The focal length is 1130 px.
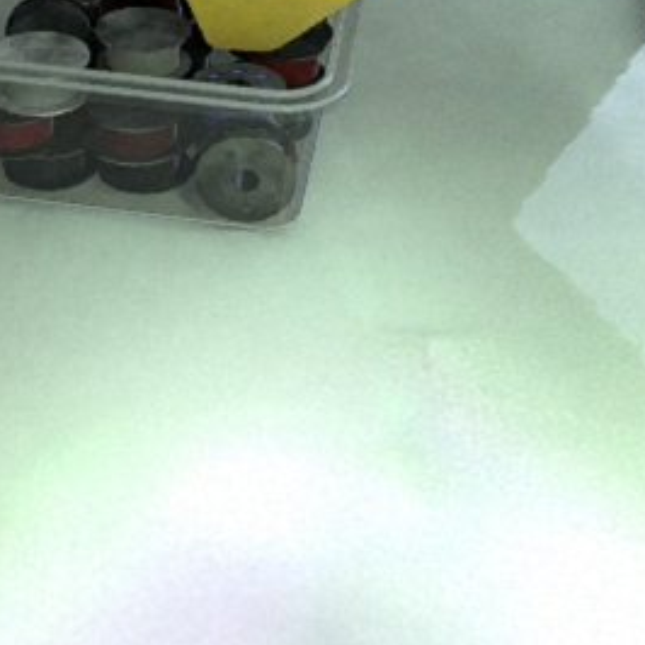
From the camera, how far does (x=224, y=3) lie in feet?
0.680

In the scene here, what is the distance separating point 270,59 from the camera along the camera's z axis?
0.830 ft

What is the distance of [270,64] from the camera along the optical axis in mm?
256

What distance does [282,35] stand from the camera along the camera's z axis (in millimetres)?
226
